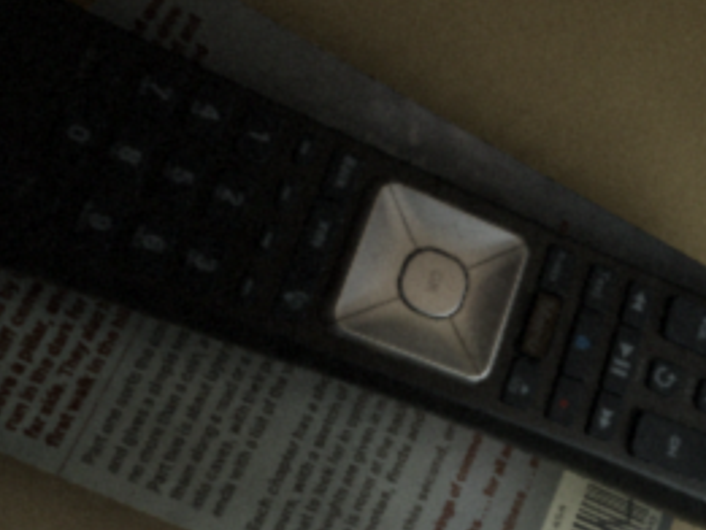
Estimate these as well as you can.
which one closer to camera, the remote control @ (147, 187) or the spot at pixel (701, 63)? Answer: the remote control @ (147, 187)
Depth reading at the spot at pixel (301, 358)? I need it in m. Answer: 0.163 m
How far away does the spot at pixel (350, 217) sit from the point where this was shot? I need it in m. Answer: 0.168 m
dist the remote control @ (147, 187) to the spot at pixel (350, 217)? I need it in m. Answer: 0.037 m
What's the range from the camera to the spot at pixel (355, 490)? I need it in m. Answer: 0.183 m
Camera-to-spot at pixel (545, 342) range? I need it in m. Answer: 0.170 m
